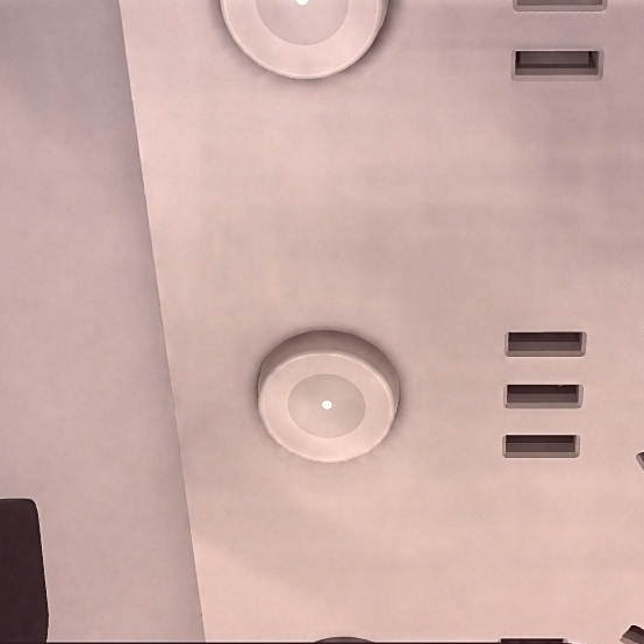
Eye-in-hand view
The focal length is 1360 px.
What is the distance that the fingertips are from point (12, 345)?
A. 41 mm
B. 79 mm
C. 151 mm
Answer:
B. 79 mm
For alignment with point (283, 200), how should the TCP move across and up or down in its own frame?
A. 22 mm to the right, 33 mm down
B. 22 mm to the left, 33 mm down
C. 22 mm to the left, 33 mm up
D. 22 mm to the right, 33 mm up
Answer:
C. 22 mm to the left, 33 mm up
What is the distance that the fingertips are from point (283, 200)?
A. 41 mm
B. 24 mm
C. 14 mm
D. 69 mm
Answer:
A. 41 mm
